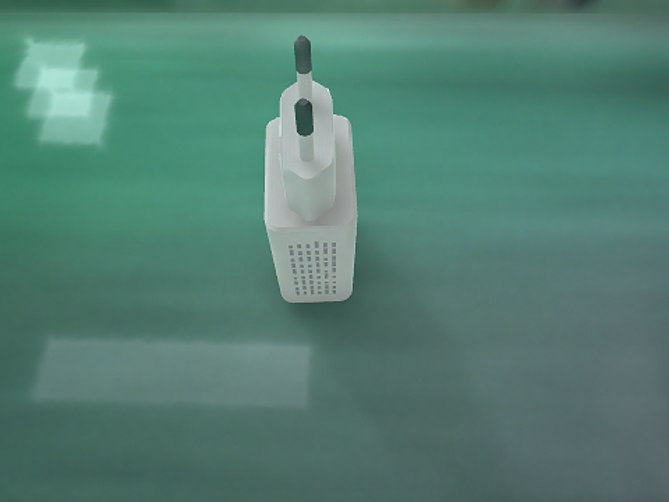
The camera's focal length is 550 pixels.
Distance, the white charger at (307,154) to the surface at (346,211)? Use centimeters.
2.3 cm
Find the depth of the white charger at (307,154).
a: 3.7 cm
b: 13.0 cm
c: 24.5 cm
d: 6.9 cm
b: 13.0 cm
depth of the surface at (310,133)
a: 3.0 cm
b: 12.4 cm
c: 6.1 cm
b: 12.4 cm
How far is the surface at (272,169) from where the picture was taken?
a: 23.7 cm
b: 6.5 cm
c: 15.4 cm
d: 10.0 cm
c: 15.4 cm
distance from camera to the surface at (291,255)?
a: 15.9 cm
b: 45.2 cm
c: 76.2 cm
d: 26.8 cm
a: 15.9 cm
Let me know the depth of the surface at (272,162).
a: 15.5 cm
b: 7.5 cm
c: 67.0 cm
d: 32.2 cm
a: 15.5 cm
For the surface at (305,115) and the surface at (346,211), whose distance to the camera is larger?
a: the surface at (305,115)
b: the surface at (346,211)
b: the surface at (346,211)
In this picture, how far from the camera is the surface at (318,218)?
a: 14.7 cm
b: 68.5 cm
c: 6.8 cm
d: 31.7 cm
a: 14.7 cm
